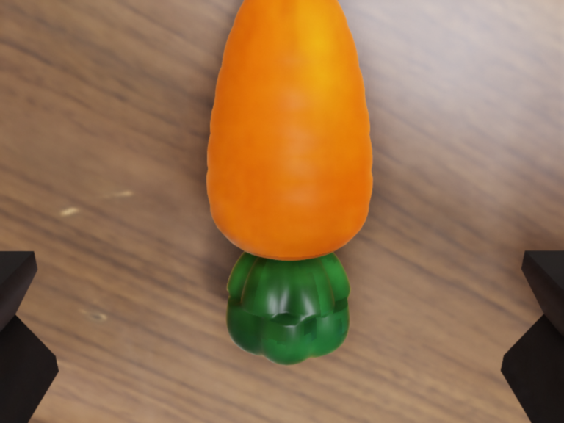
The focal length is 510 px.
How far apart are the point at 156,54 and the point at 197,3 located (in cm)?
1.7

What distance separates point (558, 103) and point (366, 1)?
0.190 feet

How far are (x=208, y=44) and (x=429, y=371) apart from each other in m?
0.121

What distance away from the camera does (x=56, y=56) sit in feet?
0.454

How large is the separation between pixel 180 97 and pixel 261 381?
3.72 inches

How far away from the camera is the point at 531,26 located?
5.15 inches

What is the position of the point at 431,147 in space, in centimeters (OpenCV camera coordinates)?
(4.1, -1.8, 14.2)

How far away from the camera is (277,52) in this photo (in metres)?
0.102

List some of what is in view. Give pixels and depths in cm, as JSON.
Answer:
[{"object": "orange carrot", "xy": [286, 291], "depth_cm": 12.2}]

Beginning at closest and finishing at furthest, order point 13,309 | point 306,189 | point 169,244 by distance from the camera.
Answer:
point 13,309
point 306,189
point 169,244

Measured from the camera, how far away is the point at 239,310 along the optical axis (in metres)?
0.125

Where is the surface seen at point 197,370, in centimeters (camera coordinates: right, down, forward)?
(-2.8, 5.2, 16.9)

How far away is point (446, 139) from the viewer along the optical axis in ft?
0.463

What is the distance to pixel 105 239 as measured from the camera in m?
0.155

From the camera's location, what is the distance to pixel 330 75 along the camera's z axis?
0.104m

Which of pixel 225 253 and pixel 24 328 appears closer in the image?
pixel 24 328

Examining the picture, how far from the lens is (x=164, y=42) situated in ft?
0.446
